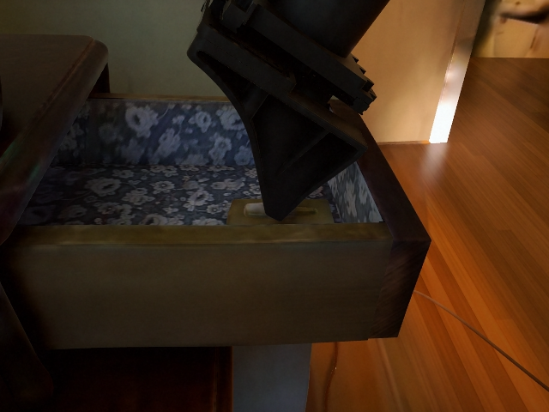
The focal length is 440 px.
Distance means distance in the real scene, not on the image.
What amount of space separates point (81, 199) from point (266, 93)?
0.17 m

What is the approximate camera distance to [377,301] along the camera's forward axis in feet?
0.75

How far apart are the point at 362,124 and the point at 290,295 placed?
5.84 inches

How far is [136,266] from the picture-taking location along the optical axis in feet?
0.66

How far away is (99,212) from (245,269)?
0.14 meters

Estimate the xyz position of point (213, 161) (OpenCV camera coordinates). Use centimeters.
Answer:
(-4.9, -3.6, 35.9)

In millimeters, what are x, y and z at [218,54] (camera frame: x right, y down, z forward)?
(-25, -67, 196)

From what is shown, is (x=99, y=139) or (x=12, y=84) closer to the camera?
(x=12, y=84)

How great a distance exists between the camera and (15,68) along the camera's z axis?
0.27 metres

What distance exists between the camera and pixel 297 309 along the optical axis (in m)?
0.23

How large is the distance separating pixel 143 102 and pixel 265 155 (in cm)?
12.8

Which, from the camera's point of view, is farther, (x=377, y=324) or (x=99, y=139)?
(x=99, y=139)

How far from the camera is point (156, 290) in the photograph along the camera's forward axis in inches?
8.31

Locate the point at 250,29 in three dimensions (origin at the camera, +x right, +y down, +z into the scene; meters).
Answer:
(-0.012, -0.090, 0.227)

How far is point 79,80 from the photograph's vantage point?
26.8cm

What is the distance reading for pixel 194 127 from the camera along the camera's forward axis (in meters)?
0.34

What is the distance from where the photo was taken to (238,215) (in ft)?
0.99

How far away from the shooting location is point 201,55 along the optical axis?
7.91 inches

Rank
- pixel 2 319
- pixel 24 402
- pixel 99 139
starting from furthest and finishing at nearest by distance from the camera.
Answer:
pixel 99 139 > pixel 24 402 > pixel 2 319

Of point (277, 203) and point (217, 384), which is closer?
point (217, 384)

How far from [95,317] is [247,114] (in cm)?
12.4

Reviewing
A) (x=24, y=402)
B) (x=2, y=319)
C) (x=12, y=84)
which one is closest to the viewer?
(x=2, y=319)

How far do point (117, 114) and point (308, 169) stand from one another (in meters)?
0.16
